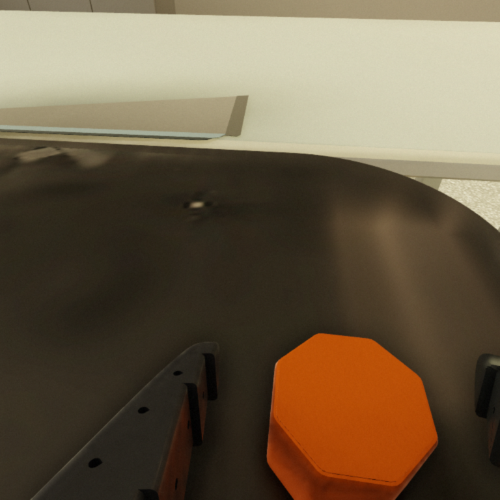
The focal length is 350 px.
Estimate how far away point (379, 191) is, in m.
0.17
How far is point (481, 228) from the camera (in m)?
0.15
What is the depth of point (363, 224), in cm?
15.0
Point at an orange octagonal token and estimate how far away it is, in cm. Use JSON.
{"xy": [327, 424], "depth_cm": 6.2}
